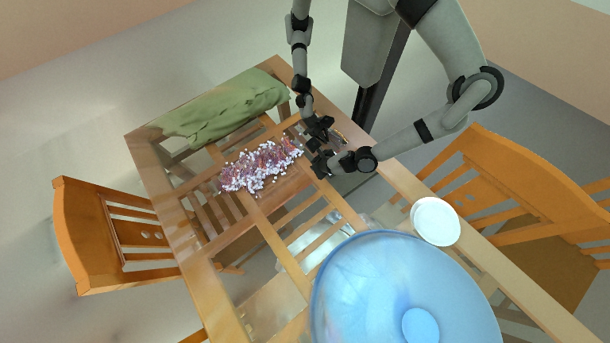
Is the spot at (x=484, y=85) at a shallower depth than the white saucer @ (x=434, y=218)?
yep
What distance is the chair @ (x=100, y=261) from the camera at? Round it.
20 inches
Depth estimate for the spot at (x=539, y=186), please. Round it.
21 inches
